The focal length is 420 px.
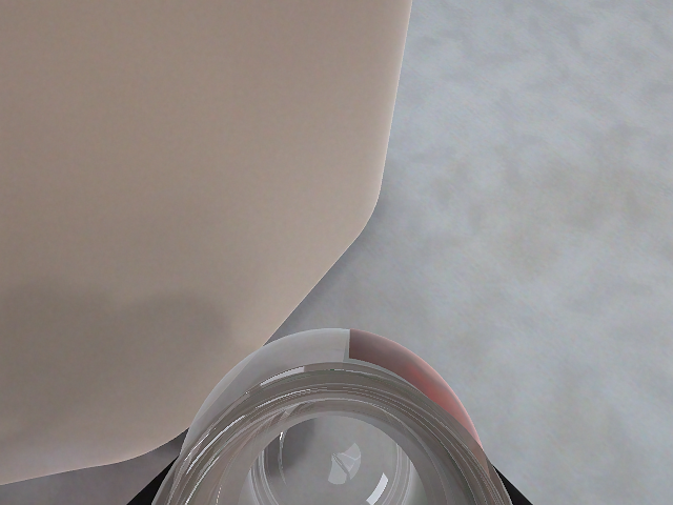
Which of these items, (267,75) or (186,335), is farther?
(186,335)

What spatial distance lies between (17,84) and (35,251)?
3.0cm

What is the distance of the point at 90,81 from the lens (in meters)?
0.063

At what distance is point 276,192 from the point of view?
5.21 inches

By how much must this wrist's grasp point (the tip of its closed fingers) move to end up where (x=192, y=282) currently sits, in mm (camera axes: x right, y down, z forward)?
(-41, -43, 20)

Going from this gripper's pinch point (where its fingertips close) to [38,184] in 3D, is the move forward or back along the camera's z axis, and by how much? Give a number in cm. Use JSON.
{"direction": "back", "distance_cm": 3.8}

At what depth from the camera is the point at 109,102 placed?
6.7 centimetres

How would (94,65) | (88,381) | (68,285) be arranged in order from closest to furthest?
(94,65), (68,285), (88,381)

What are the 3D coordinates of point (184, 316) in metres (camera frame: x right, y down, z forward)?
(-0.048, 0.020, 0.133)

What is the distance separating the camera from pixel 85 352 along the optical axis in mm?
103

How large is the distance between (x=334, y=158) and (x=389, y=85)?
35 millimetres

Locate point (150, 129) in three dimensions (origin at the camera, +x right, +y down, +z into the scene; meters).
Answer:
(-0.034, -0.022, 0.077)

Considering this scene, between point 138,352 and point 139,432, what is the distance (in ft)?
0.208

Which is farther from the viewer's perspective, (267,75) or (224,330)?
(224,330)

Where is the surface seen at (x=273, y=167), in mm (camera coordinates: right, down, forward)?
(-18, -25, 122)

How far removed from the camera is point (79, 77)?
0.061 m

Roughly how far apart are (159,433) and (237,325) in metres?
0.063

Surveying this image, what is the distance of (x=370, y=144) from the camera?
17.6 cm

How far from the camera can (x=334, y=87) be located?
0.123 m

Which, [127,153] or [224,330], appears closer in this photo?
[127,153]

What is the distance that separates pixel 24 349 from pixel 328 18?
9.8 centimetres

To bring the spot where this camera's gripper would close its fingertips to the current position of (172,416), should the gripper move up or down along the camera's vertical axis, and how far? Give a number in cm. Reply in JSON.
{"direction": "down", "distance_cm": 1.9}

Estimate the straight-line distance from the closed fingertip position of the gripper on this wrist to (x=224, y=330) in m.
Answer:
0.081

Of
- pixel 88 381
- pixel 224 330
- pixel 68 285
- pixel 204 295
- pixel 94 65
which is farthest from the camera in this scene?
pixel 224 330

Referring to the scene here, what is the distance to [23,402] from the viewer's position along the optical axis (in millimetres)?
97

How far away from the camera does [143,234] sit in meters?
0.093

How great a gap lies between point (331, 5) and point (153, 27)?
0.048 m
